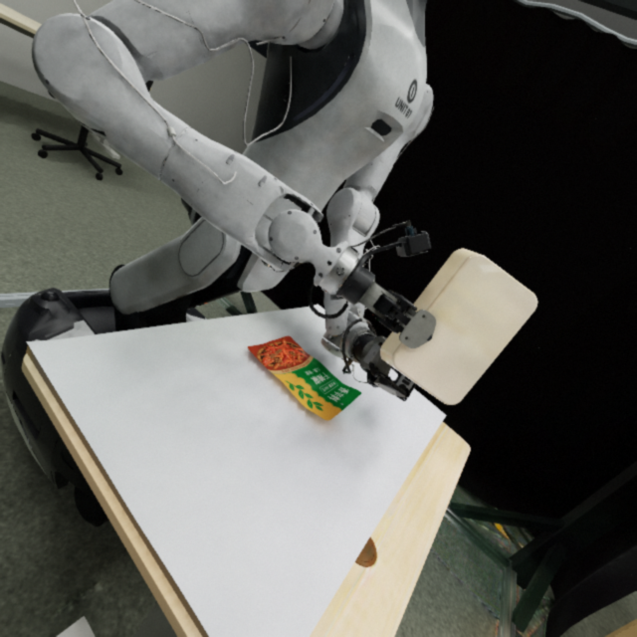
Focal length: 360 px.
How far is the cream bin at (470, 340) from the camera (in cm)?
52.6
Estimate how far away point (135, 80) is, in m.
0.422
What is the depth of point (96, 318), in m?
1.223
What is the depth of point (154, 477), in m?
0.435
